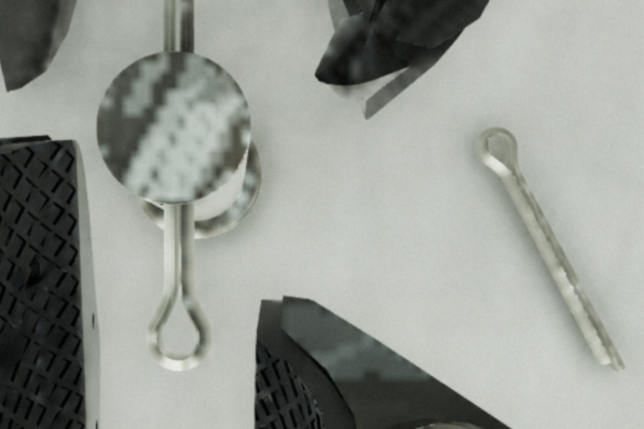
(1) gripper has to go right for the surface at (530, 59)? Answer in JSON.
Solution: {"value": true}
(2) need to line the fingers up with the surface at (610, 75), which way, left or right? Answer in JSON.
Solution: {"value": "right"}
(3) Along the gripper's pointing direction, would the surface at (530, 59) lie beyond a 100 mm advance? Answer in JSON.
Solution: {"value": false}
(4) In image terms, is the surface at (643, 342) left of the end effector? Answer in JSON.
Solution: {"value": false}
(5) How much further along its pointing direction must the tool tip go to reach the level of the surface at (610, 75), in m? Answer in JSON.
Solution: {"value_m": 0.073}
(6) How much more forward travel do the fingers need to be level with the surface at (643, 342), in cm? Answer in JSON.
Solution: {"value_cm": 5.6}
